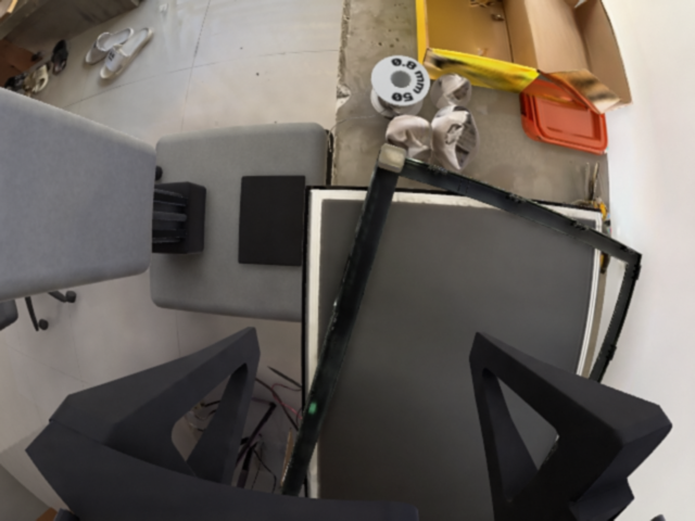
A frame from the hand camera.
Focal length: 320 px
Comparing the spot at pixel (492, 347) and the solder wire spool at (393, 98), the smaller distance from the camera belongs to the spot at pixel (492, 347).
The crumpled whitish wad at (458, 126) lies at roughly 0.252 m from the camera.
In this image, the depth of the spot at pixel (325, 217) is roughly 0.261 m.
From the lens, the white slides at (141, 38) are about 0.823 m away.
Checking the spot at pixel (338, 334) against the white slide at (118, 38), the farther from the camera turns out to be the white slide at (118, 38).
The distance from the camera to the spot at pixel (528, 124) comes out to 0.287 m.
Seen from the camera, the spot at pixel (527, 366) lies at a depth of 0.072 m.
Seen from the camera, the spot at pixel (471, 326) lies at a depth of 0.257 m.
